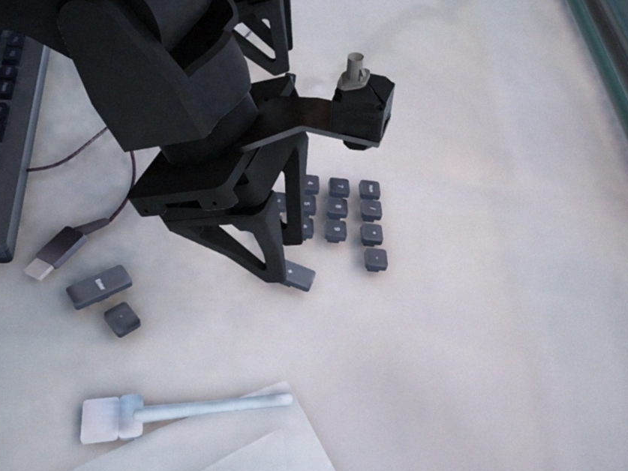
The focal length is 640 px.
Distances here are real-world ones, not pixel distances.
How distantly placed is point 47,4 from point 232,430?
0.782 feet

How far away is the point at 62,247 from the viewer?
1.333 ft

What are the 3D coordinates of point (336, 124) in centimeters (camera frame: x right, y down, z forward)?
(1.1, -5.3, 30.5)

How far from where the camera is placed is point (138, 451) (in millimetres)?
343

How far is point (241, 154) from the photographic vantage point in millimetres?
321

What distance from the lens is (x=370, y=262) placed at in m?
0.444

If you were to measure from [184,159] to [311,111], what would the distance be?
0.231ft

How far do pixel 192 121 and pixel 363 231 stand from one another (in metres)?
0.193

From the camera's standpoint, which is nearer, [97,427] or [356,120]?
[356,120]

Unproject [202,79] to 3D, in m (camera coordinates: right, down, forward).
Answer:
(-0.052, -0.073, 0.301)

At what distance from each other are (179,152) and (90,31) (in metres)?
0.074

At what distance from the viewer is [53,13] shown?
0.290 m

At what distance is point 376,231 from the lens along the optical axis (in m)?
0.464

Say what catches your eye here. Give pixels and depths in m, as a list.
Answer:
- enter keycap [113,279]: 0.395 m
- loose square keycap [124,319]: 0.379 m
- small cleaning brush [115,415]: 0.347 m

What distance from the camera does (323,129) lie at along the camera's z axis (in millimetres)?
311

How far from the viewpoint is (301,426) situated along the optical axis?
370mm

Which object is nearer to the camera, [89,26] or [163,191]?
[89,26]

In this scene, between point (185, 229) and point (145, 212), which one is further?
point (185, 229)
